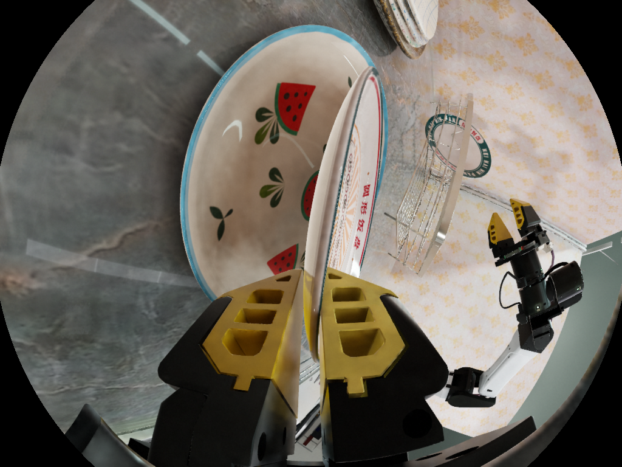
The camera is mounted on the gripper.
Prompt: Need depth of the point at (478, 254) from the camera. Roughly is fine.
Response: 29 in

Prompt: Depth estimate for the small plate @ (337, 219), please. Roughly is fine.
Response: 5 in

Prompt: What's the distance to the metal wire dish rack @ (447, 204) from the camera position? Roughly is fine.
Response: 12 in

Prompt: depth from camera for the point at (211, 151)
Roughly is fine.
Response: 3 in

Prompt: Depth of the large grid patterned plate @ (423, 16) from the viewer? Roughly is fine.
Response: 6 in

